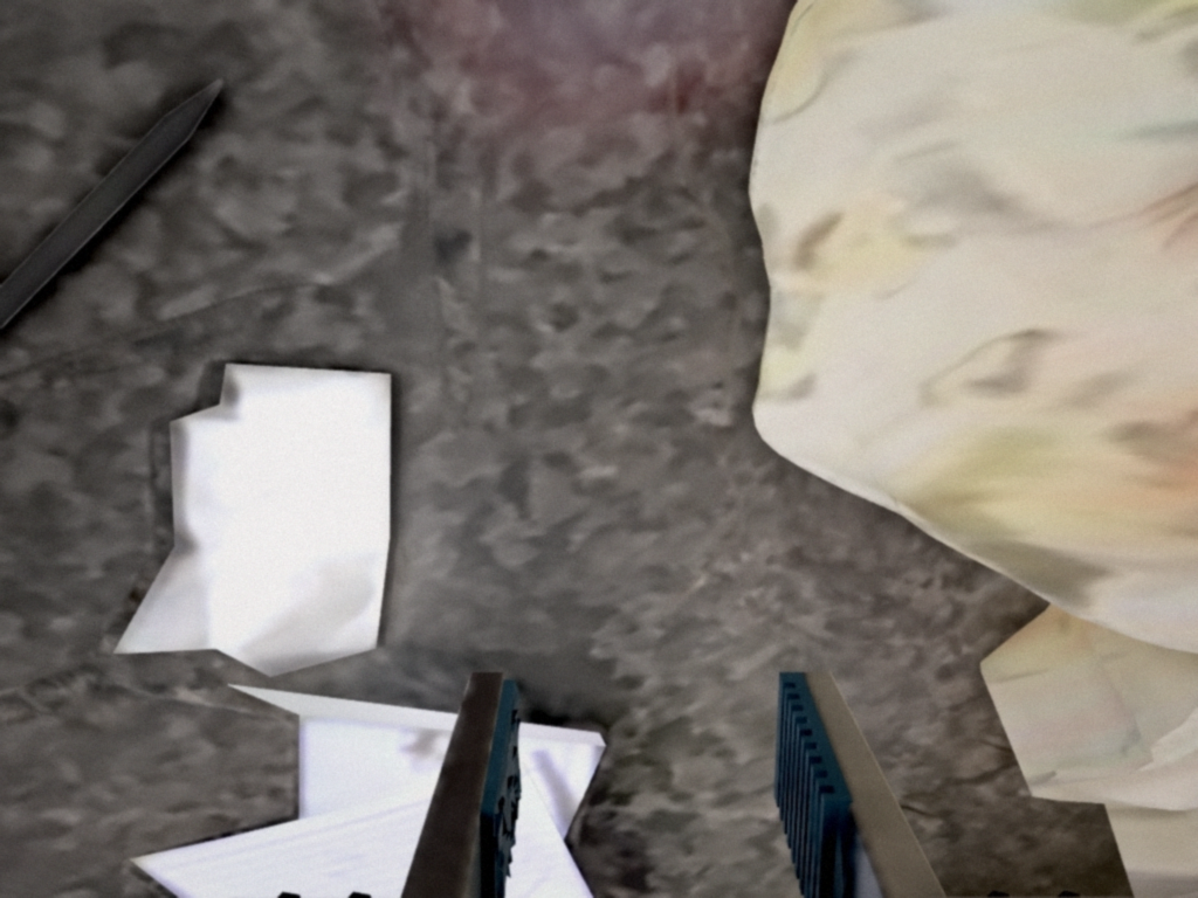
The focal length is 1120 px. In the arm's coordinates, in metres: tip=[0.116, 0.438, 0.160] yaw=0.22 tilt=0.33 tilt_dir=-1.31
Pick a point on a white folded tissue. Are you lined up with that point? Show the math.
White folded tissue: at (276, 457)
Spot straight below the gripper: (622, 330)
Error right in the image ≈ -0.104 m
Error up in the image ≈ -0.040 m
Image right, in the arm's axes = (cos(yaw), sin(yaw)) = (cos(0.22), sin(0.22)) = (0.976, 0.218)
Image up, in the arm's axes = (-sin(yaw), cos(yaw)) = (-0.218, 0.976)
Move = error right · image right + error up · image up = -0.104 · (0.976, 0.218) + (-0.040) · (-0.218, 0.976) = (-0.093, -0.062) m
New position = tip + move = (0.116, 0.438) + (-0.093, -0.062) = (0.023, 0.376) m
Distance to move = √((-0.093)² + (-0.062)²) = 0.112 m
Lined up (within 0.02 m)? 0.112 ≥ 0.02, so no
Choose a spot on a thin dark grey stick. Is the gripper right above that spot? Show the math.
Thin dark grey stick: at (91, 220)
Spot straight below the gripper: (622, 330)
Error right in the image ≈ -0.140 m
Error up in the image ≈ 0.037 m
Image right, in the arm's axes = (cos(yaw), sin(yaw)) = (cos(0.22), sin(0.22)) = (0.976, 0.218)
Image up, in the arm's axes = (-sin(yaw), cos(yaw)) = (-0.218, 0.976)
Move = error right · image right + error up · image up = -0.140 · (0.976, 0.218) + 0.037 · (-0.218, 0.976) = (-0.145, 0.006) m
New position = tip + move = (0.116, 0.438) + (-0.145, 0.006) = (-0.029, 0.444) m
Distance to move = √((-0.145)² + 0.006²) = 0.145 m
Lined up (within 0.02 m)? 0.145 ≥ 0.02, so no
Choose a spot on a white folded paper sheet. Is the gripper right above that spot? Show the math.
White folded paper sheet: at (332, 776)
Spot straight below the gripper: (622, 330)
Error right in the image ≈ -0.107 m
Error up in the image ≈ -0.190 m
Image right, in the arm's axes = (cos(yaw), sin(yaw)) = (cos(0.22), sin(0.22)) = (0.976, 0.218)
Image up, in the arm's axes = (-sin(yaw), cos(yaw)) = (-0.218, 0.976)
Move = error right · image right + error up · image up = -0.107 · (0.976, 0.218) + (-0.190) · (-0.218, 0.976) = (-0.063, -0.209) m
New position = tip + move = (0.116, 0.438) + (-0.063, -0.209) = (0.053, 0.229) m
Distance to move = √((-0.063)² + (-0.209)²) = 0.218 m
Lined up (within 0.02 m)? 0.218 ≥ 0.02, so no
